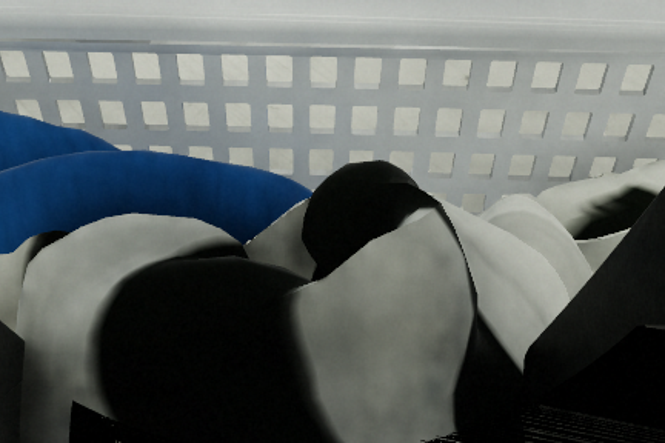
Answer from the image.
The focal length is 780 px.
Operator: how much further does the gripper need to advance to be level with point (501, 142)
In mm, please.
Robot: 103mm.
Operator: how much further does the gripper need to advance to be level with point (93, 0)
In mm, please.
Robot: 93mm.
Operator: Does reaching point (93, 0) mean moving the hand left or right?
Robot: Left.
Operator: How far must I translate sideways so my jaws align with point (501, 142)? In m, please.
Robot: Right: 0.053m.
